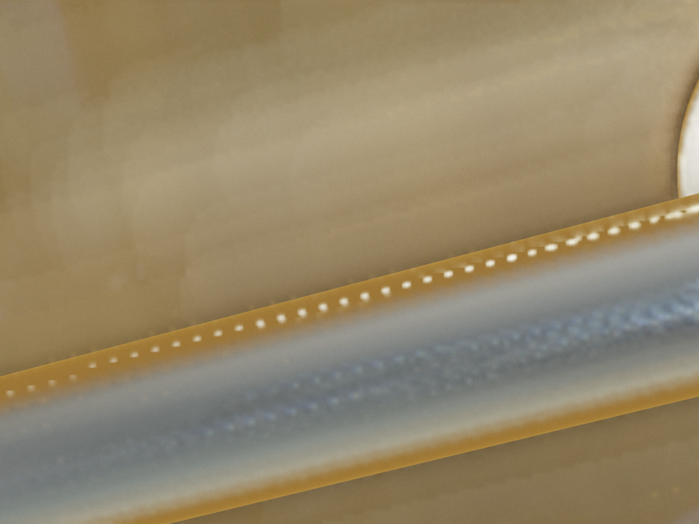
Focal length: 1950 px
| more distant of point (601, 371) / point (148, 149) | point (148, 149) |
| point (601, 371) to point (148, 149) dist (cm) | 8.4 |
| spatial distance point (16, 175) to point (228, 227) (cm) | 2.8 |
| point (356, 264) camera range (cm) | 24.1 |
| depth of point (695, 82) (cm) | 23.1 |
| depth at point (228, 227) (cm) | 24.3 |
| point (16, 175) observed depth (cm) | 24.7 |
